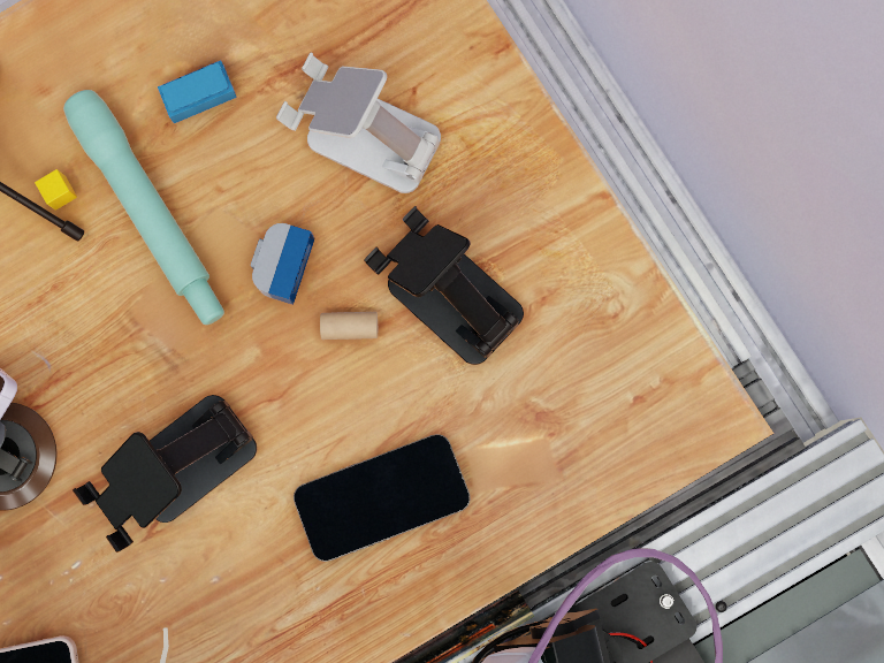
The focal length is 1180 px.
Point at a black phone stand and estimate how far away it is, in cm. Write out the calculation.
Pixel: (225, 443)
Edge pixels: (103, 514), (235, 415)
Size in pixels = sqrt((235 - 103)^2 + (514 - 415)^2) = 165 px
Actual size: about 14.1 cm
Depth = focal length * actual size / size in pixels = 1180 * 14.1 / 165 = 100.8 cm
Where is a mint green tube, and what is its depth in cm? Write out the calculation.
Pixel: (79, 107)
Edge pixels: (74, 94), (216, 320)
Size in pixels = sqrt((216 - 74)^2 + (320 - 94)^2) = 267 px
Actual size: about 24.5 cm
Depth = focal length * actual size / size in pixels = 1180 * 24.5 / 267 = 108.3 cm
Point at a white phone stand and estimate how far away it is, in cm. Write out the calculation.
Pixel: (351, 121)
Edge pixels: (308, 91), (434, 154)
Size in pixels = sqrt((434 - 308)^2 + (154 - 91)^2) = 141 px
Actual size: about 12.6 cm
Depth = focal length * actual size / size in pixels = 1180 * 12.6 / 141 = 105.4 cm
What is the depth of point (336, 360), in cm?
105.8
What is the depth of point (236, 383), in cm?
106.2
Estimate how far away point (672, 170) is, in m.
1.097
